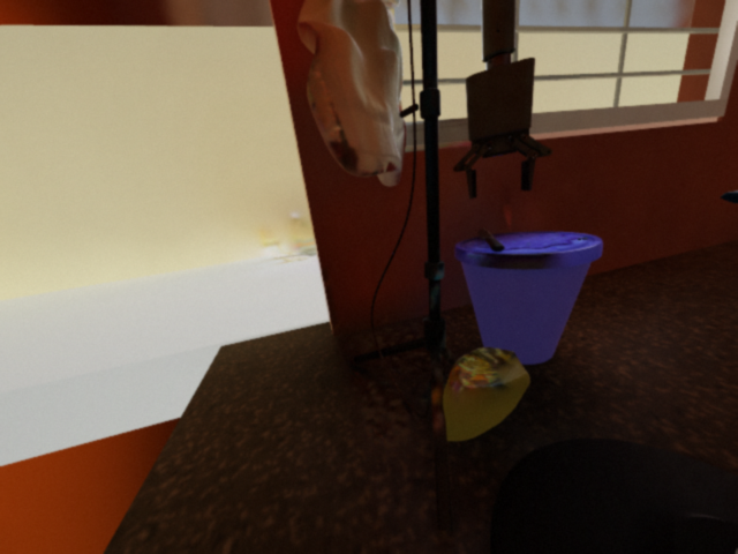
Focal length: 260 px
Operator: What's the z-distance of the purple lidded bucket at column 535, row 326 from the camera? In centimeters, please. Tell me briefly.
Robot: The purple lidded bucket at column 535, row 326 sits about 44 centimeters away.
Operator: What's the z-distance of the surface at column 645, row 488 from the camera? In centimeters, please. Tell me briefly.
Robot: The surface at column 645, row 488 sits about 24 centimeters away.
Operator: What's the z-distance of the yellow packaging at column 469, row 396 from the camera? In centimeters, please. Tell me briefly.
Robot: The yellow packaging at column 469, row 396 sits about 29 centimeters away.
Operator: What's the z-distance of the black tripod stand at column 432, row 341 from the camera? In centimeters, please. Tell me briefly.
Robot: The black tripod stand at column 432, row 341 sits about 39 centimeters away.
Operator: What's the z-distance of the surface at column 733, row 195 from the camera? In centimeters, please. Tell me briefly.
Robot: The surface at column 733, row 195 sits about 19 centimeters away.
